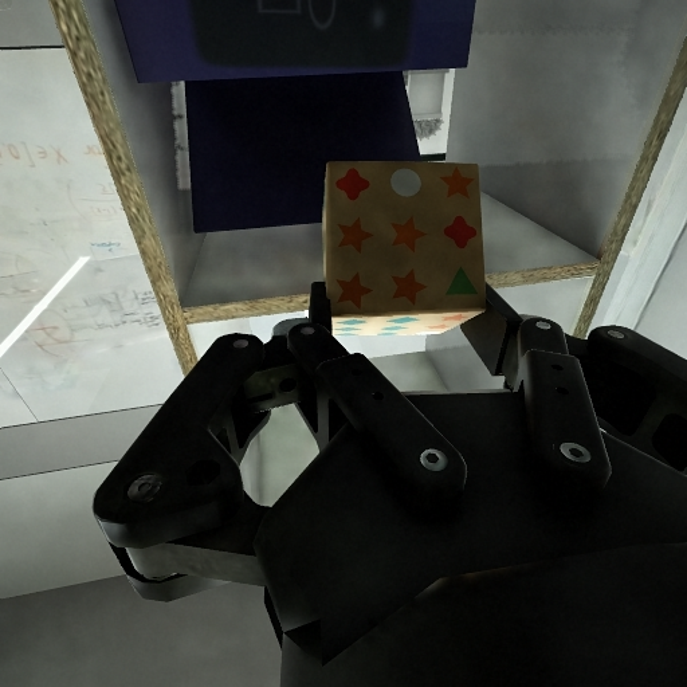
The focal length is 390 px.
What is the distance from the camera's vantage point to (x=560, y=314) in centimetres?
32.2

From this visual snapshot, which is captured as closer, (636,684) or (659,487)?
(636,684)

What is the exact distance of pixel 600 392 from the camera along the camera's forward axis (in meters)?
0.115

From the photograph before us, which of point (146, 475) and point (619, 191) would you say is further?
point (619, 191)

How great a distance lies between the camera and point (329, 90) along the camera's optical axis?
315 millimetres

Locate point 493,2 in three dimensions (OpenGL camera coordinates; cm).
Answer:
(13.8, 31.5, -35.9)

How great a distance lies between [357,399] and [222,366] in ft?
0.123

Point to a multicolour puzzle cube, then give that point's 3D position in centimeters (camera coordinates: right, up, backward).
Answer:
(389, 224), at (1.7, 4.2, -13.9)

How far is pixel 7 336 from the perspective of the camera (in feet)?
4.467

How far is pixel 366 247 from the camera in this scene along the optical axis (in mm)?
138

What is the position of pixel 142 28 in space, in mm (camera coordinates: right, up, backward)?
(-97, 151, -187)

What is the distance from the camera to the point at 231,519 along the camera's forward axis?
70mm

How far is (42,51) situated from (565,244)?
1.306 m

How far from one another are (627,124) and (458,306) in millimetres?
209

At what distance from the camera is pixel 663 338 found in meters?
1.322

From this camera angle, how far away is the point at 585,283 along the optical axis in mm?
290

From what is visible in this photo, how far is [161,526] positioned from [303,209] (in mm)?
258

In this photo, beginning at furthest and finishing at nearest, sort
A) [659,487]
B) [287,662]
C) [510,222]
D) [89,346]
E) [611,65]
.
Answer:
[89,346] → [510,222] → [611,65] → [659,487] → [287,662]
